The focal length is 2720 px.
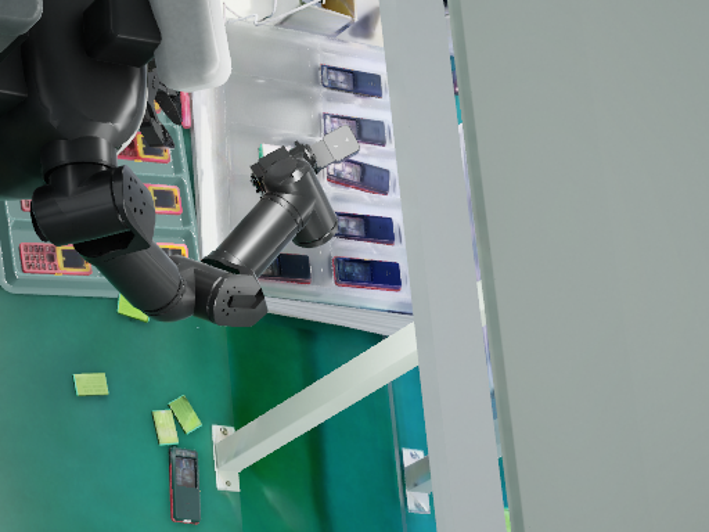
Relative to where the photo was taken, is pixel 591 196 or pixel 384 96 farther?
pixel 384 96

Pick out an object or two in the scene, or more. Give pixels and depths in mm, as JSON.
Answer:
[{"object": "metal post", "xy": [310, 399], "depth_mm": 4035}]

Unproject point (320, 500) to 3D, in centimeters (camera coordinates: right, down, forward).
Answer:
(-5.4, 37.4, 433.5)

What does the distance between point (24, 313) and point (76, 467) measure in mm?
251

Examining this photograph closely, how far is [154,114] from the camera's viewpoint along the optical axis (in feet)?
13.817

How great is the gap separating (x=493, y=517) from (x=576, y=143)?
2.051 ft

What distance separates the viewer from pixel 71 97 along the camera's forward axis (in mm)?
3628

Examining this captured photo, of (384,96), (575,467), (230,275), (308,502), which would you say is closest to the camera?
(575,467)

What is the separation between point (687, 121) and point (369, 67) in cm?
84.8

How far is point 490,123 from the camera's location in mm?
3708

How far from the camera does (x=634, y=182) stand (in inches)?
150.34

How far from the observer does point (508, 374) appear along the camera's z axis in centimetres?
356.5

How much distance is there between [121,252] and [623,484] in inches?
29.21

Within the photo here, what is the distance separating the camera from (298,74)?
4550 mm

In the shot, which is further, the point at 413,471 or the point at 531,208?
the point at 413,471

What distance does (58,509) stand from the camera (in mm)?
4068

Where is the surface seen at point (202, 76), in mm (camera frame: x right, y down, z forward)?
(-203, -253, 3637)

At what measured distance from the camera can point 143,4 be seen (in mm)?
3642
